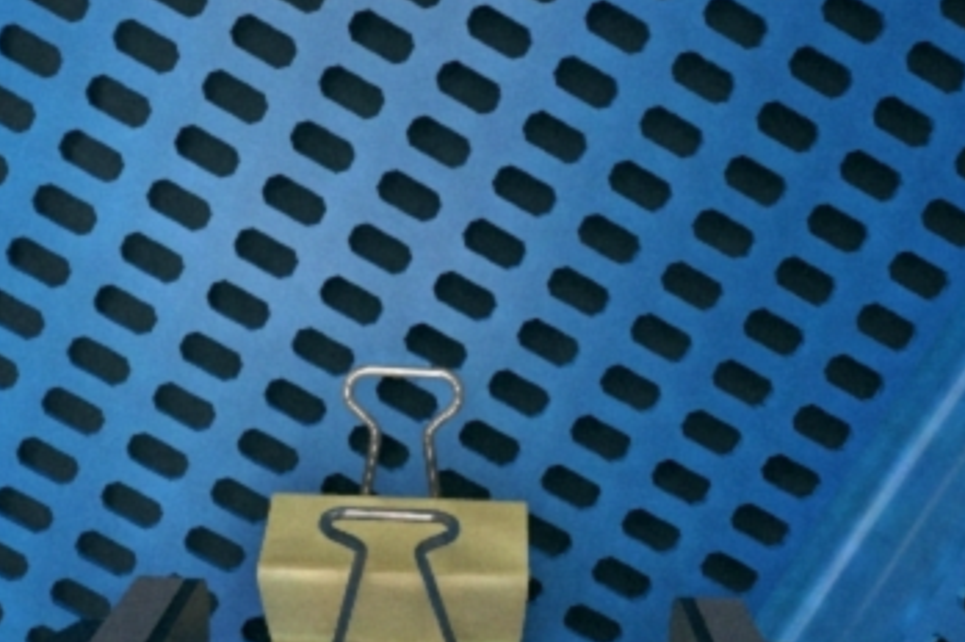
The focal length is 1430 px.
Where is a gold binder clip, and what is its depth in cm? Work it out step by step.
Position in the image: (355, 568)
Edges: (268, 513), (528, 513)
Apparent span = 528 - 268 = 260 px
Actual span: about 3.2 cm
Depth = focal length * actual span / apparent span = 1430 * 3.2 / 260 = 17.6 cm
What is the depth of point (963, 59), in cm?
17.1
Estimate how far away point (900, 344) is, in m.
0.182
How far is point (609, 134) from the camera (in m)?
0.172
